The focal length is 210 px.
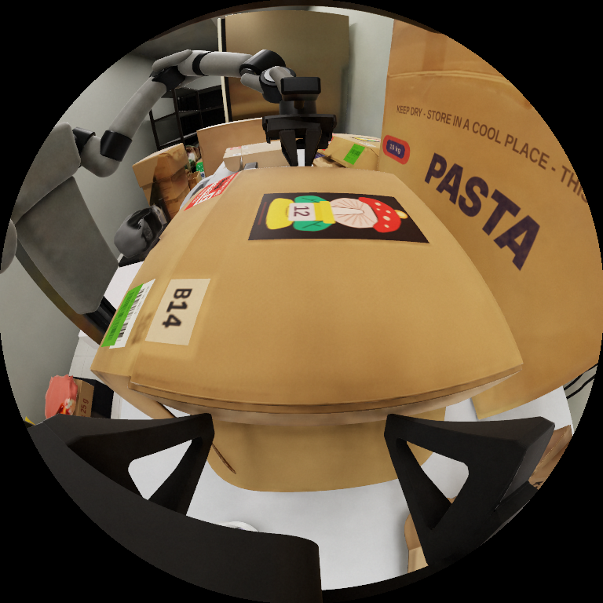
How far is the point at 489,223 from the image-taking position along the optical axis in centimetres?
13.7

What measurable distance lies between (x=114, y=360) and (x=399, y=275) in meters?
0.165

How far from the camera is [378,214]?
14.7 centimetres

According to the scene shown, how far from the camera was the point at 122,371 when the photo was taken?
0.071m

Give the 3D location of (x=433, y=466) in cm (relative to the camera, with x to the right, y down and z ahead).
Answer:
(14.0, 17.5, 14.0)

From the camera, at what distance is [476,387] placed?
0.216 ft

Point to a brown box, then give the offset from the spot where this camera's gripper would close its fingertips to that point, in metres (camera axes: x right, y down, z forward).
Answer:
[266,338], offset (-0.013, -0.049, -0.006)

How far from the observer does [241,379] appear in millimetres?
71

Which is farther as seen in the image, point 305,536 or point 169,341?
point 305,536

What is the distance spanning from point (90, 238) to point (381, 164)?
639mm

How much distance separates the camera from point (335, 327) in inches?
3.38

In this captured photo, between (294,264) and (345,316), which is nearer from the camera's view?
(345,316)

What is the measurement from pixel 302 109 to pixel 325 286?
0.904 feet

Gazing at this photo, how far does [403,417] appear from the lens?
75 mm

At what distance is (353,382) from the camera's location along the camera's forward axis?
0.231 ft

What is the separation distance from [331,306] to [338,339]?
0.017m

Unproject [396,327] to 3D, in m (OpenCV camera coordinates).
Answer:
(0.042, 0.012, 0.085)

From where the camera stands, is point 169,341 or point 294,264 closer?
point 169,341
